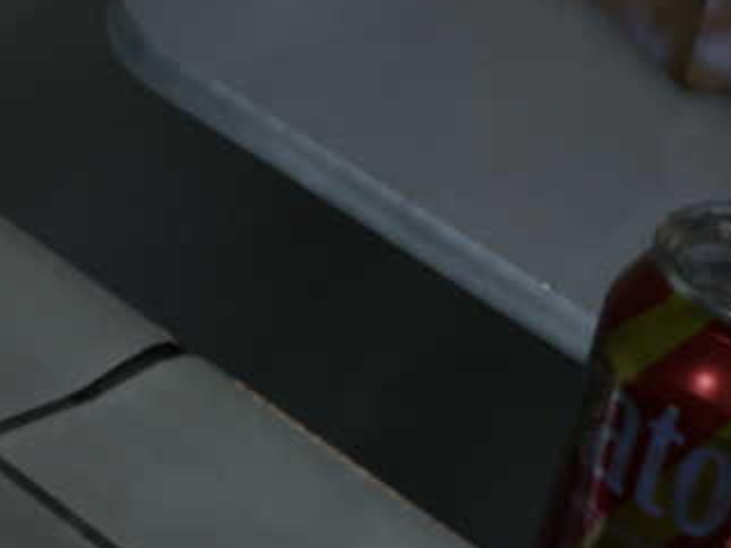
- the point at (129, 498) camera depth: 45.4 cm
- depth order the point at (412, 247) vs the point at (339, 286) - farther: the point at (339, 286)
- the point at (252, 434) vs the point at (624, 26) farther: the point at (624, 26)
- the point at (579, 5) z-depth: 118.8 cm
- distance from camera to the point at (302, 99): 105.2 cm
